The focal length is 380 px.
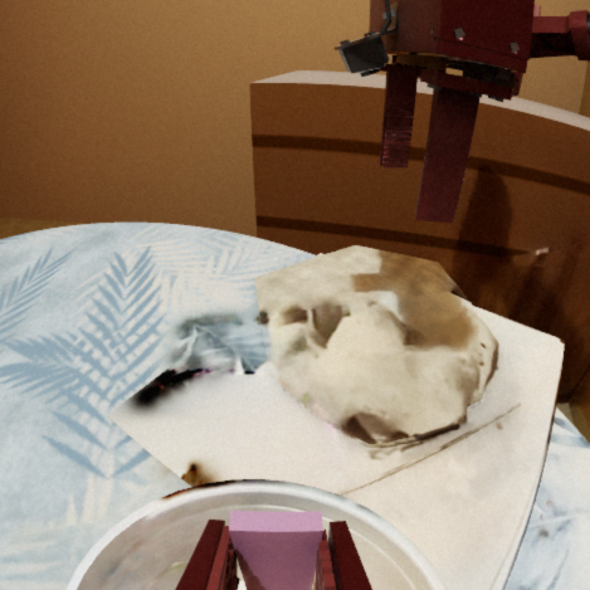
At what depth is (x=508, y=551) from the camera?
0.558 ft

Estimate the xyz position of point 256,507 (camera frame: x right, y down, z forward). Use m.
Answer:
(-0.013, 0.073, 0.116)

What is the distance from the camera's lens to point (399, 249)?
899 mm

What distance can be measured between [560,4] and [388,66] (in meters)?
1.509

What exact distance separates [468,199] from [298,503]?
0.825 meters

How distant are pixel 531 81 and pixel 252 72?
116.3 cm

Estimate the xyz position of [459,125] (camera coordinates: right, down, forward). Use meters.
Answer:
(0.081, -0.083, 0.162)

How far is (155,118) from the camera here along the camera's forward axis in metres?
1.650

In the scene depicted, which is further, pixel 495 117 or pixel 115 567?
pixel 495 117

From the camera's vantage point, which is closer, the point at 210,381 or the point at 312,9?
the point at 210,381

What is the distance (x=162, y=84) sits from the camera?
5.028ft

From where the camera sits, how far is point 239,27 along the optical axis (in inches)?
51.38

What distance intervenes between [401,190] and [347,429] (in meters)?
0.681

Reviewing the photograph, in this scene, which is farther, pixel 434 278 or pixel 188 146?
pixel 188 146

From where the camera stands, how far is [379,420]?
0.241 meters

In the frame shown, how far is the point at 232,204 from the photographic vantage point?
1847 mm

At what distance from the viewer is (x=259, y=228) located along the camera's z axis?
950mm
